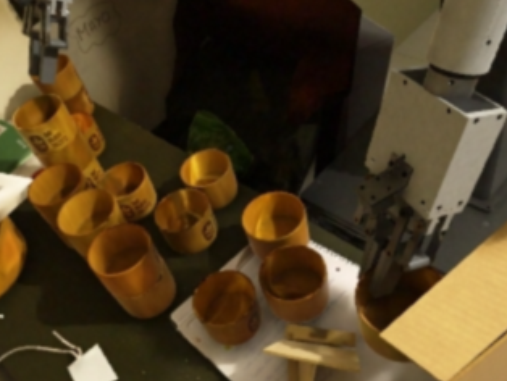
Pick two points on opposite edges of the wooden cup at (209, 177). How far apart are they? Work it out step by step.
Physical size ≈ 10.0 cm
Edges: (197, 152), (224, 206)
Apparent size = √((224 - 197)² + (206 - 152)²) = 60 px
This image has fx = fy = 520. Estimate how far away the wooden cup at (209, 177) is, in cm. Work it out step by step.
Depth = focal length × physical size / apparent size = 520 × 10.0 / 60 = 86.7 cm
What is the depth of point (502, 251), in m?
0.440
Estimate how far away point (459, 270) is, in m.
0.440
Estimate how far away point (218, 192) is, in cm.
80.8
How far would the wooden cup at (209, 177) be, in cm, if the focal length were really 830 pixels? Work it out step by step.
Depth = focal length × physical size / apparent size = 830 × 10.0 / 60 = 138.3 cm
